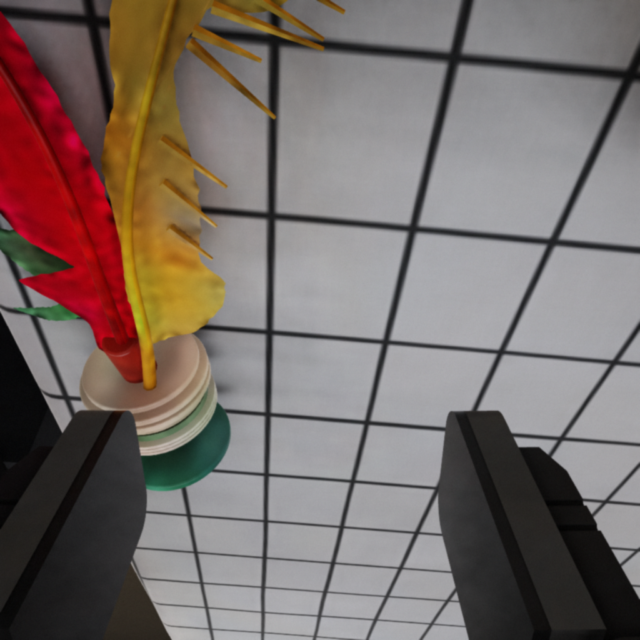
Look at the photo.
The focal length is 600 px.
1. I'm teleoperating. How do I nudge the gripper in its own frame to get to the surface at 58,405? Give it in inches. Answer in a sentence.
It's 3.8 in to the left, 2.9 in down and 5.0 in forward in the gripper's frame.
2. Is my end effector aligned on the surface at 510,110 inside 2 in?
No.
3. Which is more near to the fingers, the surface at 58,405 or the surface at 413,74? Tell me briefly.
The nearer one: the surface at 413,74.
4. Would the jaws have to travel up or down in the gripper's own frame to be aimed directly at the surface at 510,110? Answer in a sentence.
For pointing at the surface at 510,110, the required vertical shift in gripper coordinates is up.
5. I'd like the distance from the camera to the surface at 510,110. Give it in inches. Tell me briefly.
Around 5.4 in.
